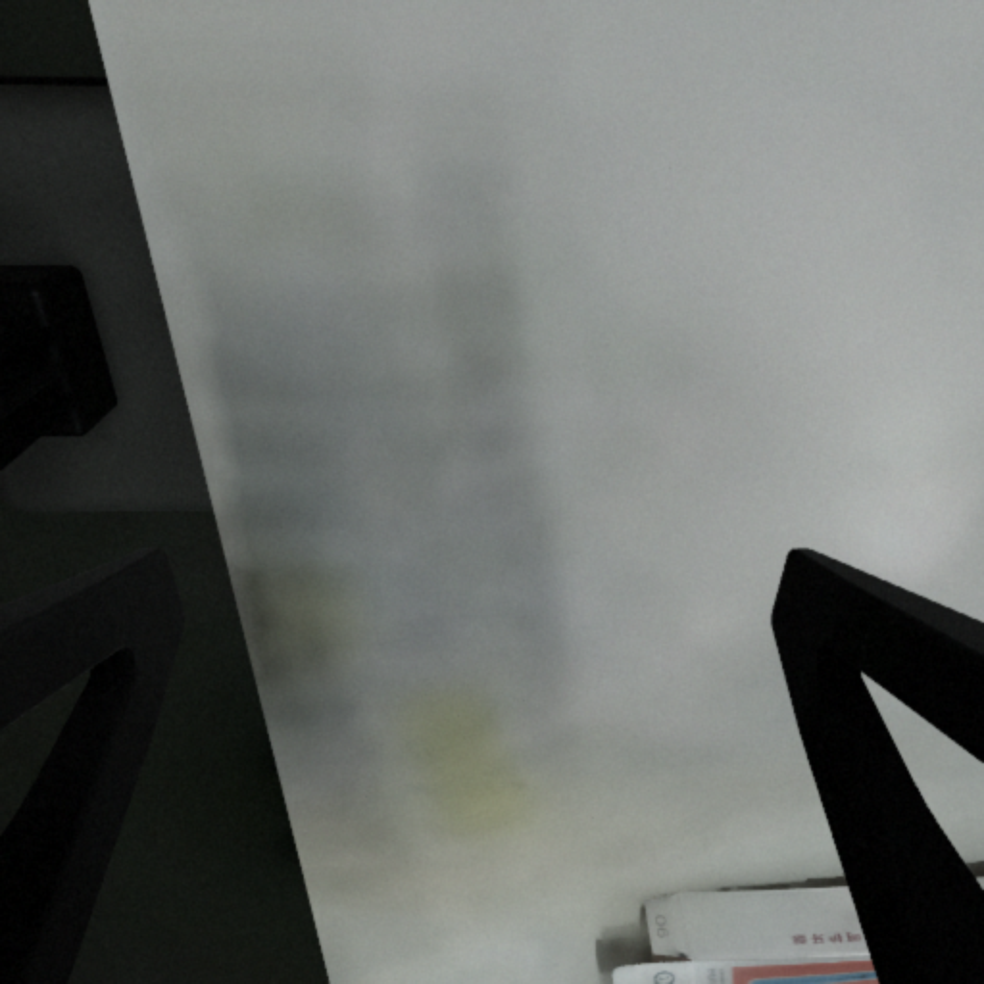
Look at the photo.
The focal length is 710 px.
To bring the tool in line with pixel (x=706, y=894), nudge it right.
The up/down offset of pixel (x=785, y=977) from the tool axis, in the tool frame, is 31 cm down.
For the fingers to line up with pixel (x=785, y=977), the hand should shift 14 cm right.
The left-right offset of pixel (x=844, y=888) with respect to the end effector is 17 cm right.
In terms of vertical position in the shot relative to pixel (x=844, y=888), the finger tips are further up.
